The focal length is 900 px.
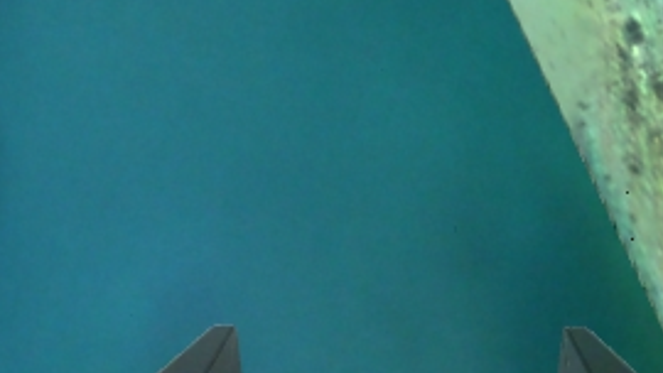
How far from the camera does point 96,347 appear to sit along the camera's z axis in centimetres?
21.9

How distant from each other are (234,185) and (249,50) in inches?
1.30

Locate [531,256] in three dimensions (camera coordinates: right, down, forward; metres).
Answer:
(0.046, 0.016, 0.206)

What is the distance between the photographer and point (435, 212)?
0.689 ft

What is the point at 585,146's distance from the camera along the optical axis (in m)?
0.20

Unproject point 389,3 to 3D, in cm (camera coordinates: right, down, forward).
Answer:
(1.4, -4.4, 21.6)

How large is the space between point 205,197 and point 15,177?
4.7cm

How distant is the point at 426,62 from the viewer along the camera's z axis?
0.21 m

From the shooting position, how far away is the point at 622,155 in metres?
0.20

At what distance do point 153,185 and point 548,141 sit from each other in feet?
0.31

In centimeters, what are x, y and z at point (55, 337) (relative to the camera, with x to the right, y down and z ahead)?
(-6.5, 3.5, 22.1)

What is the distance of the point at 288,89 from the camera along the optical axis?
8.56 inches

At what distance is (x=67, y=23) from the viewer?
22.7 cm

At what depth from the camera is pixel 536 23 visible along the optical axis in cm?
20.8

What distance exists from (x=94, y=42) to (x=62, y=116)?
0.064 feet

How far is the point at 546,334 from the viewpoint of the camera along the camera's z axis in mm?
204

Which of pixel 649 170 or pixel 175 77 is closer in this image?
pixel 649 170

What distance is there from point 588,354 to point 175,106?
0.14 m

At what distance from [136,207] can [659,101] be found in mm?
126
